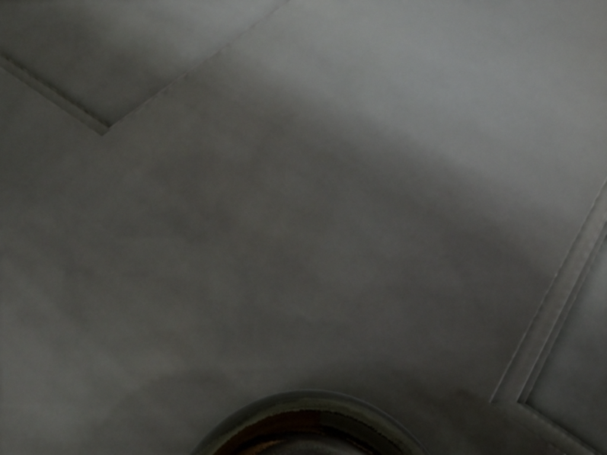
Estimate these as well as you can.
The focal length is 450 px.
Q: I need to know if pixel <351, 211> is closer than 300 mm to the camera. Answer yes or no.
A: Yes
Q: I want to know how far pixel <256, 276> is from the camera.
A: 157 mm
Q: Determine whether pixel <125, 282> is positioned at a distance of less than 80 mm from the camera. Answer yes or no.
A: No
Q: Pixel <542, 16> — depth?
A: 240 mm
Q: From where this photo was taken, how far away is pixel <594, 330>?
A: 164 mm
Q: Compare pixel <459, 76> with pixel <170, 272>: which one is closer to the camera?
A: Pixel <170, 272>
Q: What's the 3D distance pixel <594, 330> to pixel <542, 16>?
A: 168 mm
